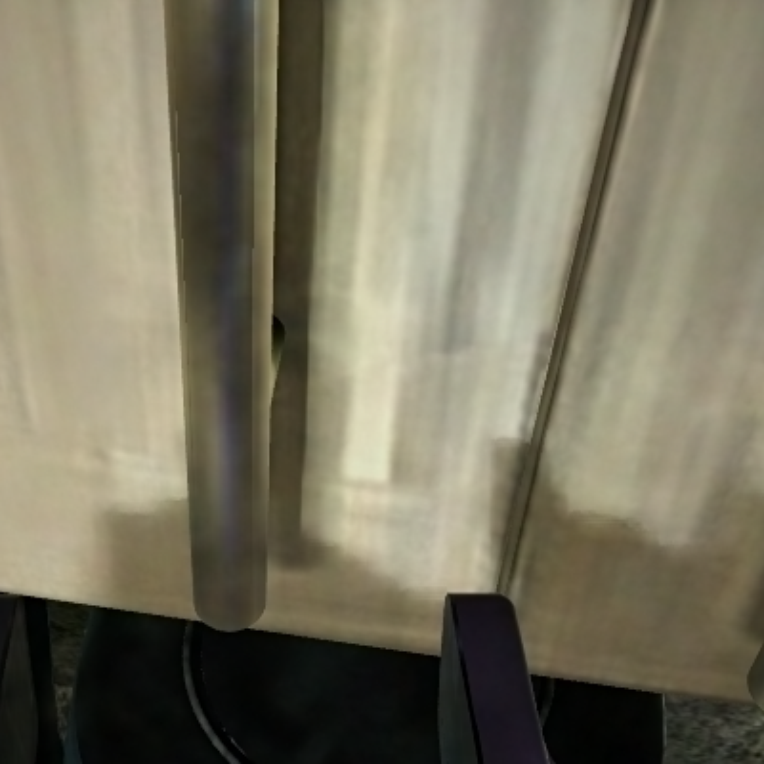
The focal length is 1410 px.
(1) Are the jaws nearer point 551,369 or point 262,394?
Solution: point 262,394
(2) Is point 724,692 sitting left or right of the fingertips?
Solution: right
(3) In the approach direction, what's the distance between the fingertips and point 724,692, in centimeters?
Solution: 8.2 cm
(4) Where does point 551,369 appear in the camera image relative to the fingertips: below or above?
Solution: above
